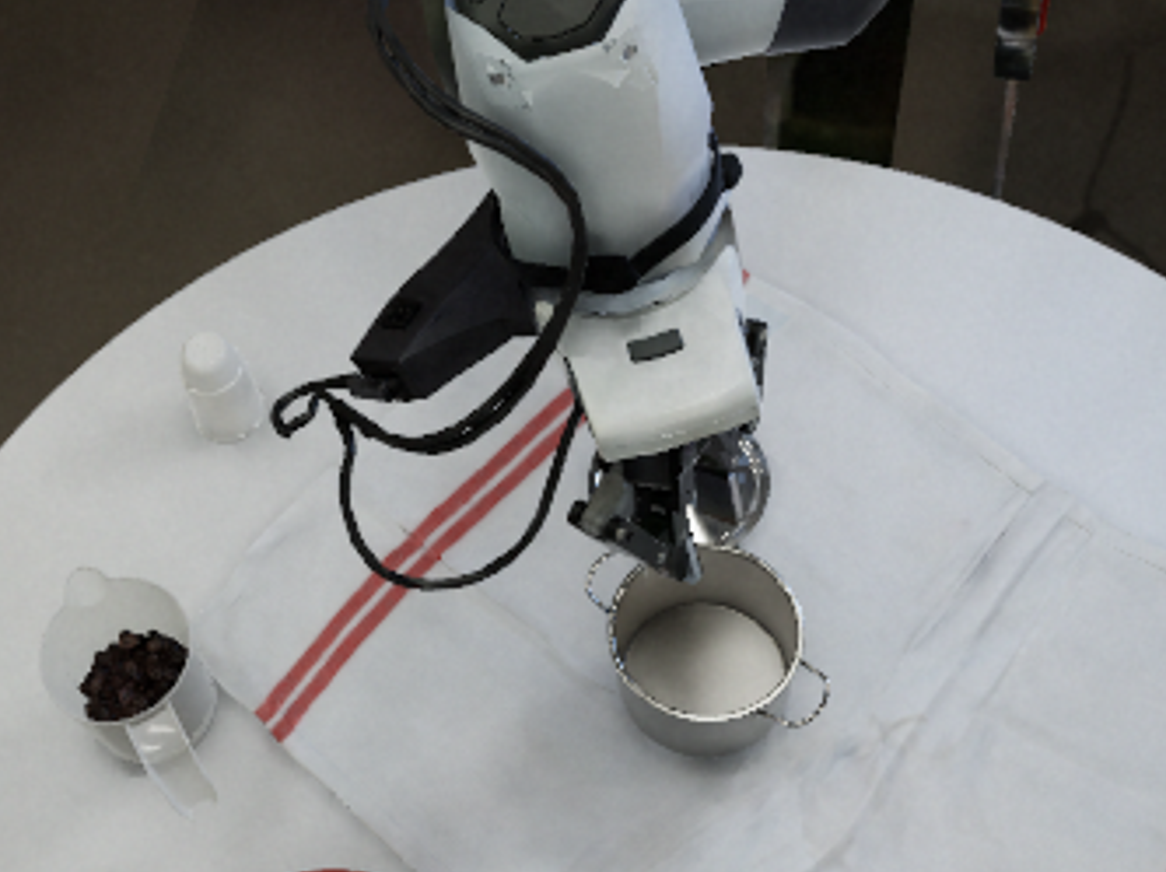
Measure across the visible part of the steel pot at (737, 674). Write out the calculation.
Actual size ≈ 9.8 cm
Edge pixels: (616, 674), (797, 603)
Size in the image = √((797 − 616)² + (674 − 603)²) = 194 px
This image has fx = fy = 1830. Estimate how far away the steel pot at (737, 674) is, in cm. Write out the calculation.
Distance from the camera = focal length × actual size / size in the image = 1830 × 9.8 / 194 = 92.4 cm
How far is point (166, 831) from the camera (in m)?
0.987
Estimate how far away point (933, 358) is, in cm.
103.9
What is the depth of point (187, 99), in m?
2.193
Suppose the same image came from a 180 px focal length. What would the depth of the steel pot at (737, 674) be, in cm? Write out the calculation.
Distance from the camera = focal length × actual size / size in the image = 180 × 9.8 / 194 = 9.1 cm
